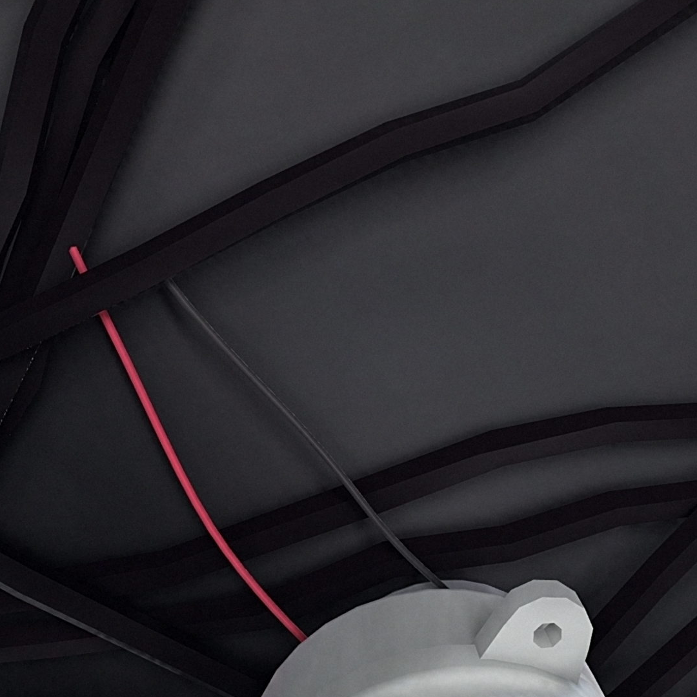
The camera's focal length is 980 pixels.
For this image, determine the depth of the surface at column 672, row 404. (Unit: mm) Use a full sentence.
The camera is separated from the surface at column 672, row 404 by 100 mm.
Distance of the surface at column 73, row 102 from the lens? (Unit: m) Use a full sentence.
The surface at column 73, row 102 is at a depth of 0.082 m.
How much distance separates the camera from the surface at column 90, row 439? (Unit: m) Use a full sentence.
In camera coordinates, the surface at column 90, row 439 has a depth of 0.093 m.
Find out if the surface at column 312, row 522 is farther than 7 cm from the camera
yes
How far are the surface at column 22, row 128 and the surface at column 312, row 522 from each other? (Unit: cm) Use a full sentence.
The distance from the surface at column 22, row 128 to the surface at column 312, row 522 is 4.4 cm.
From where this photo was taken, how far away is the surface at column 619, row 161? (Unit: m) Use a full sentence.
In camera coordinates, the surface at column 619, row 161 has a depth of 0.097 m.
